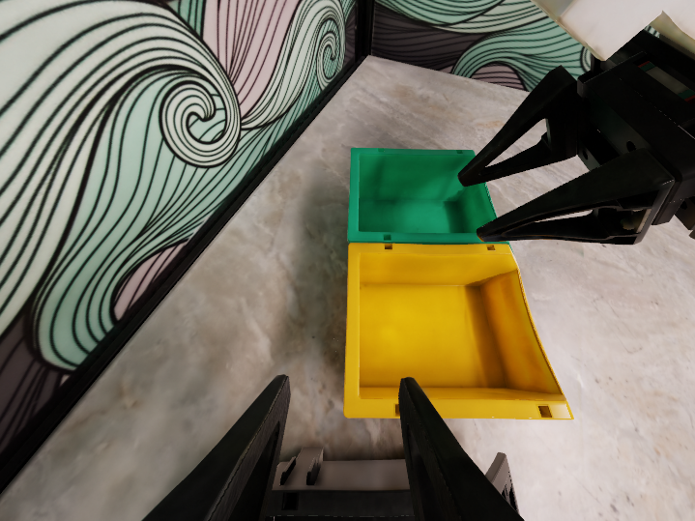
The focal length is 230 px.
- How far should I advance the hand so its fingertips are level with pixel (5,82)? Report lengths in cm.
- 10.8 centimeters from the fingertips.
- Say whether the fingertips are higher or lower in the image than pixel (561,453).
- The fingertips are higher in the image.
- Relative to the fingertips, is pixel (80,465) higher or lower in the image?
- Pixel (80,465) is lower in the image.
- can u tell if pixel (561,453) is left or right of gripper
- Pretty sure it's right.
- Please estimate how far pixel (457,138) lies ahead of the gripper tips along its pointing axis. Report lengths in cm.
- About 36.2 centimeters, forward only.
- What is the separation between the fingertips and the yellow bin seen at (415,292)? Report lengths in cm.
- 17.7 centimeters.
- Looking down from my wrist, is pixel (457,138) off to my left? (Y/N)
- N
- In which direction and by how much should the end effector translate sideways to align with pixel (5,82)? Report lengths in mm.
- For pixel (5,82): 216 millimeters to the left.
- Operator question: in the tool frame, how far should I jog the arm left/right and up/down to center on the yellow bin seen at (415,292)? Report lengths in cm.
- You'd move 7.0 centimeters to the right and 5.9 centimeters down.
